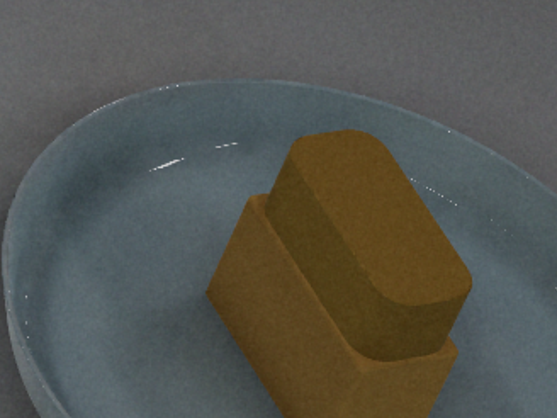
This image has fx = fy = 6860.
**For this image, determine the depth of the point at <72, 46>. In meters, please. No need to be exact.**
1.8

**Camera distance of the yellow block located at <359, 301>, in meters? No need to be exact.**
1.7

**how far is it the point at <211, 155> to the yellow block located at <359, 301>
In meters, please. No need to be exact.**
0.1

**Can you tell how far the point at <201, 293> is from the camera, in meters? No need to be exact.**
1.8

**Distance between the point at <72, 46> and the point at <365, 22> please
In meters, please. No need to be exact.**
0.1

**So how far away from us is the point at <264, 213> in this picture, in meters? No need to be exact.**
1.7

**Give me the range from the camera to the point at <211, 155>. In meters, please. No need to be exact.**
1.8

